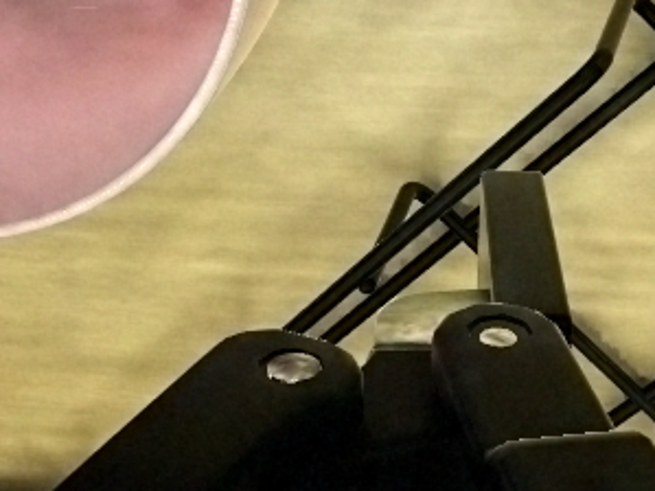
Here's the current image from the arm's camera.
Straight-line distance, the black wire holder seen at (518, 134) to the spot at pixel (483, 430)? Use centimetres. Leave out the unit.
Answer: 14.4
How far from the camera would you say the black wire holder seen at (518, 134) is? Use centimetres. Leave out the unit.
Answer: 24.8
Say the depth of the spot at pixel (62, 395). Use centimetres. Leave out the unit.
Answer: 37.2
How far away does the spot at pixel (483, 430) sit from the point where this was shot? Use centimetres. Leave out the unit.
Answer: 11.0
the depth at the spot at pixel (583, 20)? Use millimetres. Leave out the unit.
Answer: 289
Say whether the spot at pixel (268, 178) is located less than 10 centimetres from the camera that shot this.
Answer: no
